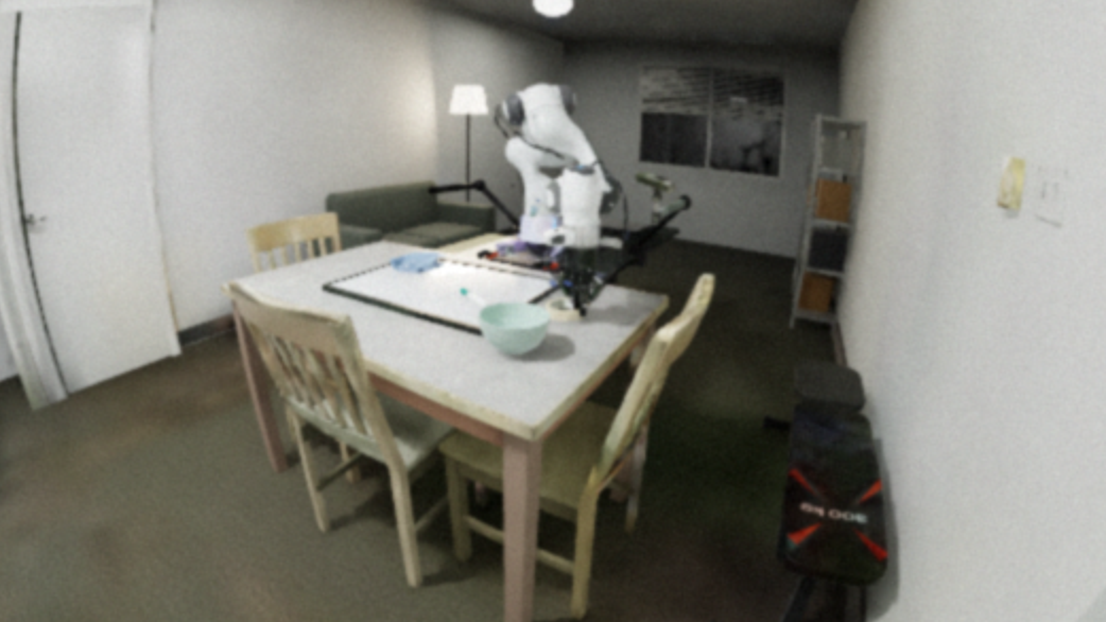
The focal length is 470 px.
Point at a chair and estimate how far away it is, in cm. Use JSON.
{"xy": [565, 491], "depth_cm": 97.6}
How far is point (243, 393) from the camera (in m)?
2.053
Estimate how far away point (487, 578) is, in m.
1.190
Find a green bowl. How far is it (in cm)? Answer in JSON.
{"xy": [508, 319], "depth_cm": 105.0}
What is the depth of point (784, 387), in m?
2.227
